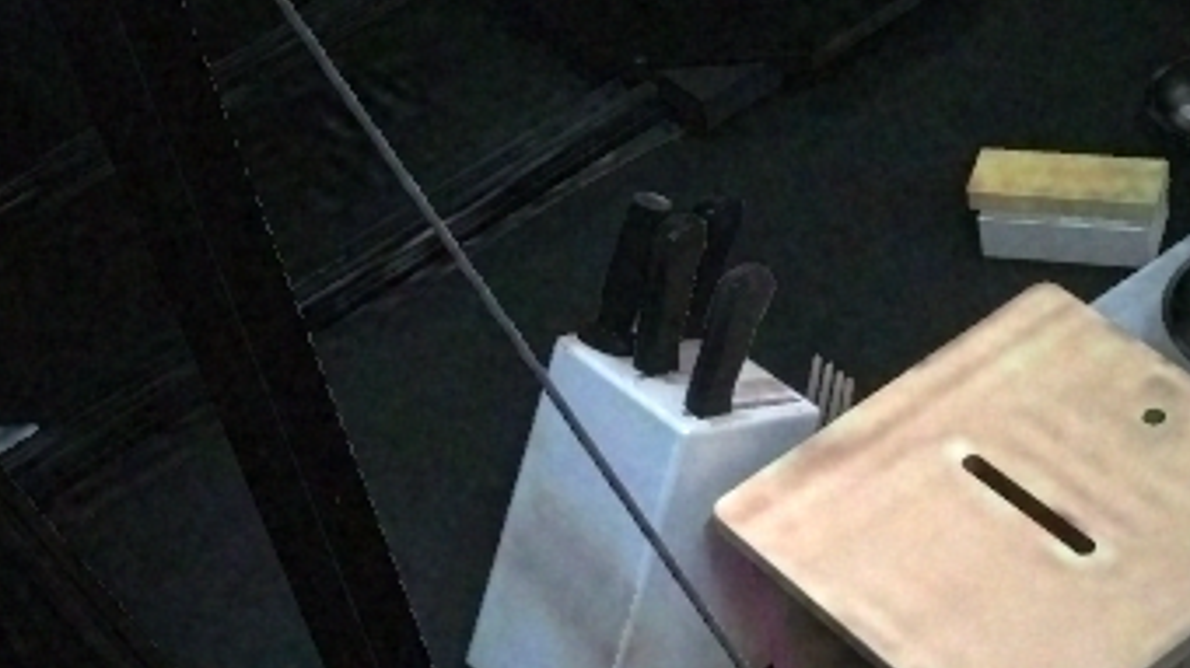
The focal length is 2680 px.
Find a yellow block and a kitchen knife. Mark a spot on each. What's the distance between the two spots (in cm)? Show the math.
Yellow block: at (1114, 194), depth ≈ 105.9 cm
Kitchen knife: at (666, 327), depth ≈ 89.2 cm
Difference in the image plane ≈ 19.2 cm
Depth difference = 105.9 - 89.2 = 16.7 cm
Total distance = √(difference in the image plane² + depth difference²) = √(19.2² + 16.7²) = 25.4 cm
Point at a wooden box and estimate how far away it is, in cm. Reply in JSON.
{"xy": [960, 550], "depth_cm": 84.2}
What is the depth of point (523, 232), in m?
1.167
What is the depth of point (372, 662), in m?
0.621
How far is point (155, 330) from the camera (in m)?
1.172
